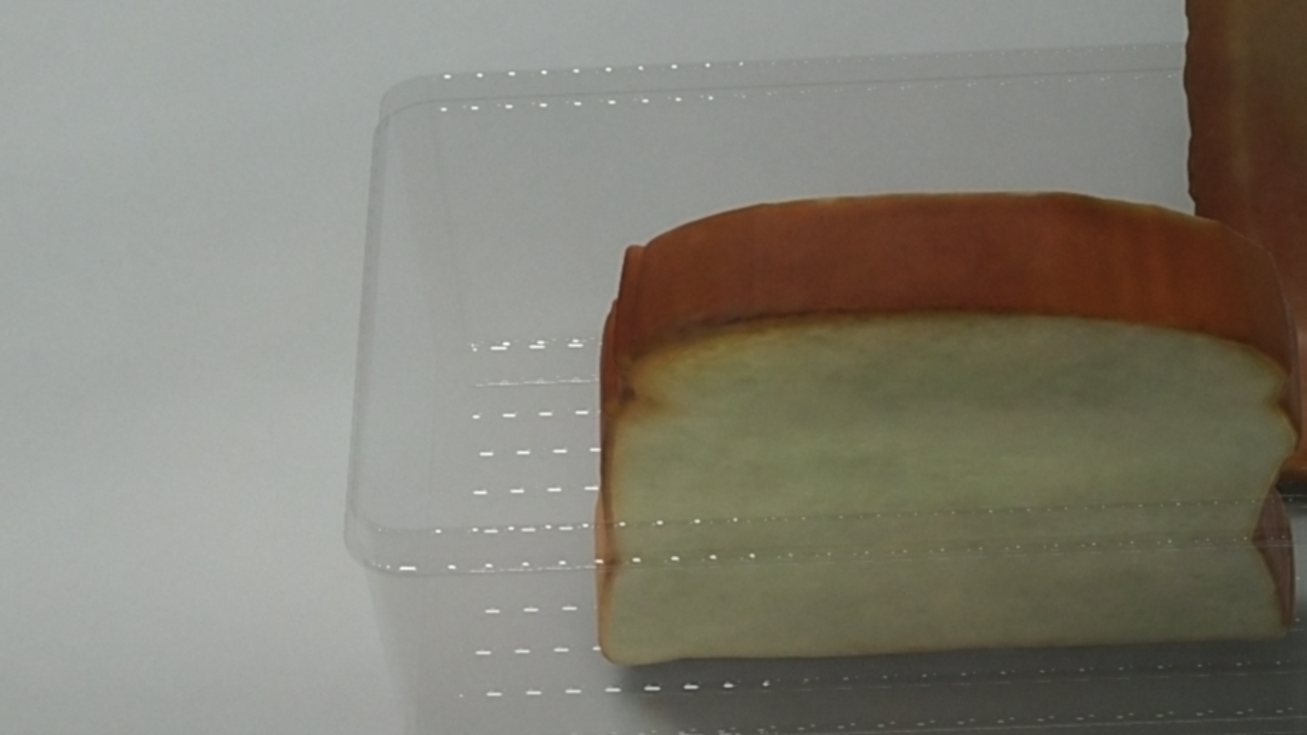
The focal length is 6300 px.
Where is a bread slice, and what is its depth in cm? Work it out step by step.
Location: (767, 302)
Edges: (599, 363), (1298, 336)
Apparent size = √((1298 − 599)² + (363 − 336)²) = 700 px
Real size ≈ 9.9 cm
Distance = focal length × real size ÷ apparent size = 6300 × 9.9 ÷ 700 = 89.1 cm
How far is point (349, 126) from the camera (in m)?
1.150
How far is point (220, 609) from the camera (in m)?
1.031
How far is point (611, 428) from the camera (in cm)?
91.9
